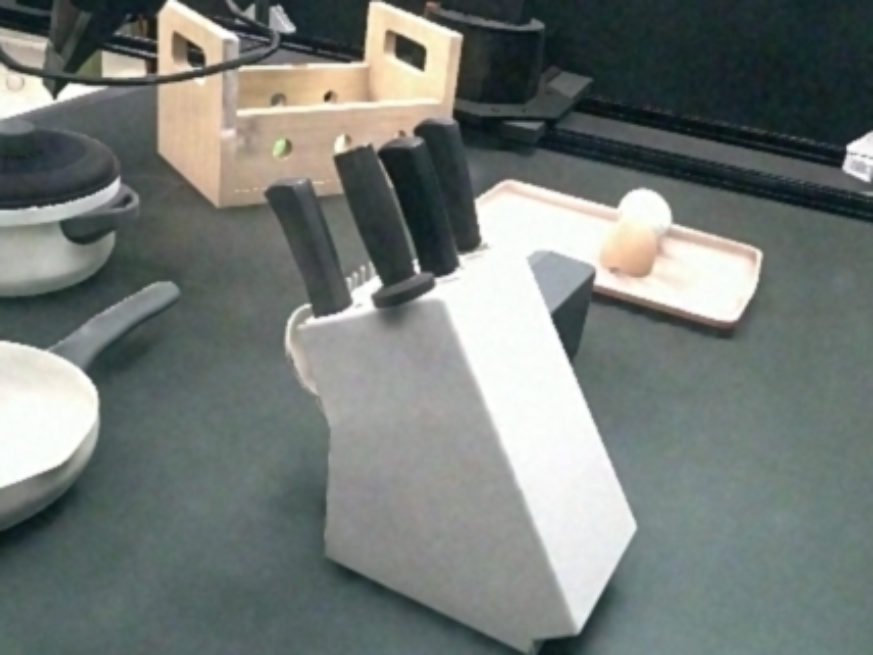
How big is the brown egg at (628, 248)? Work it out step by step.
Actual size ≈ 4.0 cm
Edge pixels: (622, 271), (638, 218)
Size in pixels = √((638 − 622)² + (271 − 218)²) = 55 px
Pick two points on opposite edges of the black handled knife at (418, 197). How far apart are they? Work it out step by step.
Actual size ≈ 5.3 cm
Edge pixels: (397, 138), (447, 275)
Size in pixels = √((447 − 397)² + (275 − 138)²) = 146 px
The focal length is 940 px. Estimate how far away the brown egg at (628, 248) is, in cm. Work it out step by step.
Depth = focal length × actual size / size in pixels = 940 × 4.0 / 55 = 68.4 cm
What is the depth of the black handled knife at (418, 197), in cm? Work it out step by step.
Depth = focal length × actual size / size in pixels = 940 × 5.3 / 146 = 34.1 cm
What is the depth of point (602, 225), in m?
0.761
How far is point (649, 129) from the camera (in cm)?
106.1
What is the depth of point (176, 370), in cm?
49.7
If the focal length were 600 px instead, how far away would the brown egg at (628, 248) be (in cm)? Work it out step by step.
Depth = focal length × actual size / size in pixels = 600 × 4.0 / 55 = 43.6 cm
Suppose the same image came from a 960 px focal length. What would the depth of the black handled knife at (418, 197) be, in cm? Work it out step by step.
Depth = focal length × actual size / size in pixels = 960 × 5.3 / 146 = 34.8 cm
